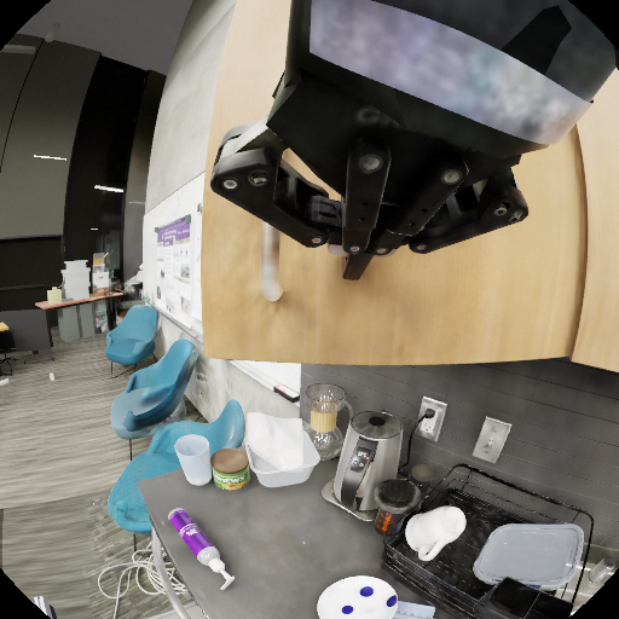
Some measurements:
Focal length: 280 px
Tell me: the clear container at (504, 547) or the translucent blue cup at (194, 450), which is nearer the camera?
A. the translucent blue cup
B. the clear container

B

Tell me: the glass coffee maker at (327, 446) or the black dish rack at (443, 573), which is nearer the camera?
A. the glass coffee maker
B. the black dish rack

B

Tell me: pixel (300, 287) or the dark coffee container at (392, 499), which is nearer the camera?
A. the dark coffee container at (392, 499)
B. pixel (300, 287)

B

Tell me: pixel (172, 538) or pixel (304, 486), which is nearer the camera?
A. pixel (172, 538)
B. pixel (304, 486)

A

